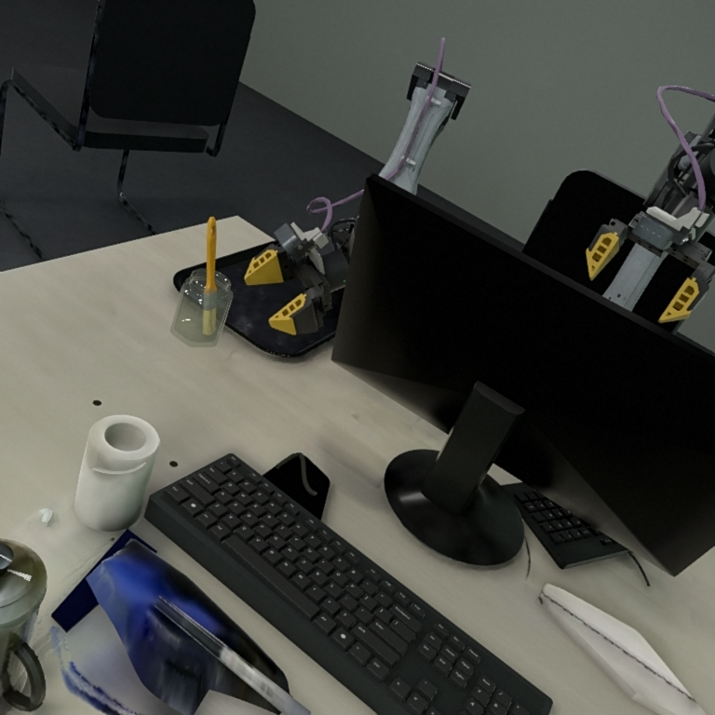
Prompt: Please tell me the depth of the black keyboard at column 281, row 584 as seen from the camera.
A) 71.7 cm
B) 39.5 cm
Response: A

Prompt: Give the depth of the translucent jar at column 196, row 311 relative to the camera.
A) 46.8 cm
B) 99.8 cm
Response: B

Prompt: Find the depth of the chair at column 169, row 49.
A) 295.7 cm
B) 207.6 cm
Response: B

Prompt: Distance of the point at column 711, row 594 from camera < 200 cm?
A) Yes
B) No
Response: A

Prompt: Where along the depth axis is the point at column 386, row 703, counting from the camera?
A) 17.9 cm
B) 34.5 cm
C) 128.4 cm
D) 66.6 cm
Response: D

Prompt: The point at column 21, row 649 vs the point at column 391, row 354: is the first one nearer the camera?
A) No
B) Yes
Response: B

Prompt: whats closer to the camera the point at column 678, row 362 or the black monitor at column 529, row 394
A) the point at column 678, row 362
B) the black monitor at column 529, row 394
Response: A

